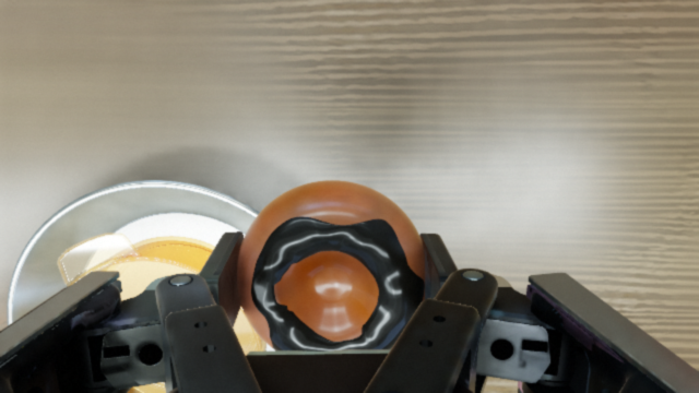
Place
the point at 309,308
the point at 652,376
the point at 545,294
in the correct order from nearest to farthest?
the point at 652,376
the point at 545,294
the point at 309,308

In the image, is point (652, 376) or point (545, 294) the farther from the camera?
point (545, 294)

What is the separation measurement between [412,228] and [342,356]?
0.066 metres

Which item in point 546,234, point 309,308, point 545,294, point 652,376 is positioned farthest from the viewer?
point 546,234

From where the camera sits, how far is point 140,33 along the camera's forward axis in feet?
0.734

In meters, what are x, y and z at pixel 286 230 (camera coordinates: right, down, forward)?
(-0.018, 0.010, 0.159)

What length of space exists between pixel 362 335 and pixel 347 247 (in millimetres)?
28

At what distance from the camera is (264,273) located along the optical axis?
0.161 m

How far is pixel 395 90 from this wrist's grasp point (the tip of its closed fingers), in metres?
0.079

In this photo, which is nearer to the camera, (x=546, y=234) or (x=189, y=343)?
(x=189, y=343)

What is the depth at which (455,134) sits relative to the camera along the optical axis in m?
0.232

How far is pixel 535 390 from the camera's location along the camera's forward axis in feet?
0.432

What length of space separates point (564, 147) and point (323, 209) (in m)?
0.123

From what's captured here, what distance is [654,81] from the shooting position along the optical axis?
8.81 inches

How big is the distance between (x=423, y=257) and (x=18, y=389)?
4.17 inches

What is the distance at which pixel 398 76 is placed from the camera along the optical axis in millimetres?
226

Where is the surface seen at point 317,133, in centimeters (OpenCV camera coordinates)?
(-1.3, -2.6, 23.3)

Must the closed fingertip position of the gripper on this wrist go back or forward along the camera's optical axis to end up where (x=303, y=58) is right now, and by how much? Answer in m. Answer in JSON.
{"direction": "forward", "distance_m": 0.039}

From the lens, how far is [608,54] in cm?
22.1

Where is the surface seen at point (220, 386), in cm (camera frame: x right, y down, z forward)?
(-2.1, 3.0, 9.0)

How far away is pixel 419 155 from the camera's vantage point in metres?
0.235

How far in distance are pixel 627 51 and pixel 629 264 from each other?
0.298ft

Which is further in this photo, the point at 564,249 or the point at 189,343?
the point at 564,249

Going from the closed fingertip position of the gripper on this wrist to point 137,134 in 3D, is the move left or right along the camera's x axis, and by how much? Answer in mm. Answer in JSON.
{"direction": "left", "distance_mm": 83}

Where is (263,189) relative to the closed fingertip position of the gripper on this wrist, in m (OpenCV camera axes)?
(-0.031, -0.023, 0.055)

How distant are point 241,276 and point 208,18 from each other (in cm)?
11.1

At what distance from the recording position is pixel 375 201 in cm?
16.4
